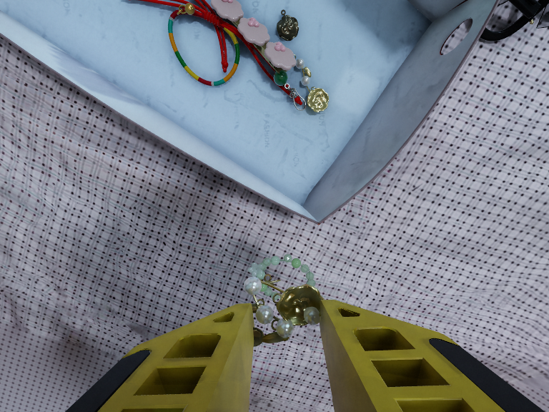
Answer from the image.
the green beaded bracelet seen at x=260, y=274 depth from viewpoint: 21.2 cm
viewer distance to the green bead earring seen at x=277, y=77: 17.1 cm
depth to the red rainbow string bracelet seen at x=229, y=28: 16.8 cm
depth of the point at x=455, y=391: 4.3 cm
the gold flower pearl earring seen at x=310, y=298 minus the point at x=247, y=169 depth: -11.0 cm
